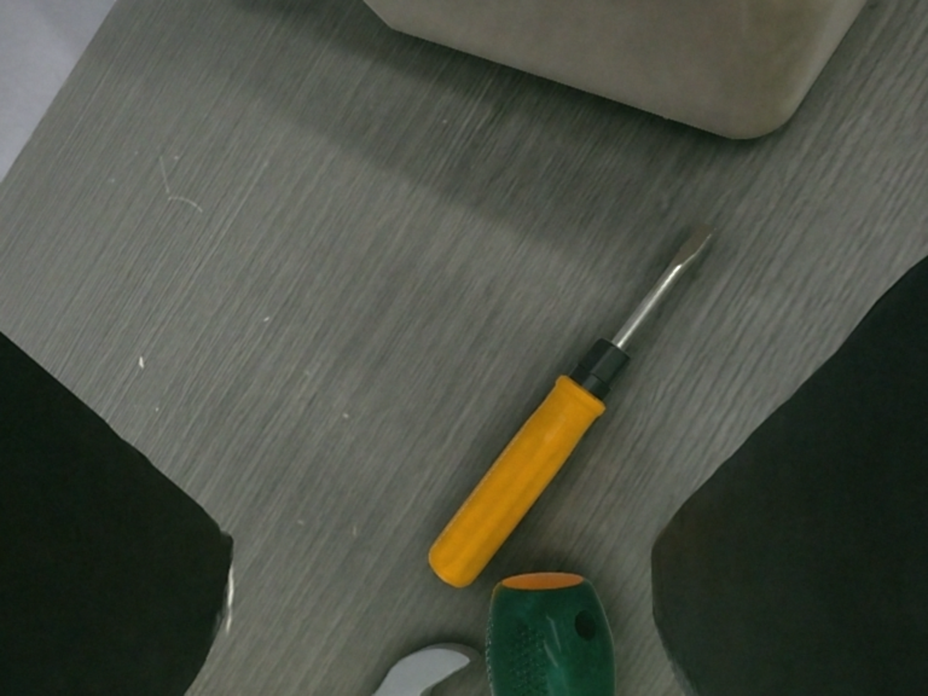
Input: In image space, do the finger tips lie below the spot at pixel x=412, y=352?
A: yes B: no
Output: A
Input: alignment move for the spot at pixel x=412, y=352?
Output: 1.6 cm left, 0.5 cm up
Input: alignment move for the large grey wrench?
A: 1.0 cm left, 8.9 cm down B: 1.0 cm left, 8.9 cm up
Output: A
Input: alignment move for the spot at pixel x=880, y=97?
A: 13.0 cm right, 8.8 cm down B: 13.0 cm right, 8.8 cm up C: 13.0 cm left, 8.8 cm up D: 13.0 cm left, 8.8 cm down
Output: B
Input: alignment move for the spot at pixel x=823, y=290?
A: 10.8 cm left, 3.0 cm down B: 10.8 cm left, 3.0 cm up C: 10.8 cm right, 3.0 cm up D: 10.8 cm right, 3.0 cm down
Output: C
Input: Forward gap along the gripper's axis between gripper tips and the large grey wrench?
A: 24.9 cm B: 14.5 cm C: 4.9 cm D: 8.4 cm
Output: D
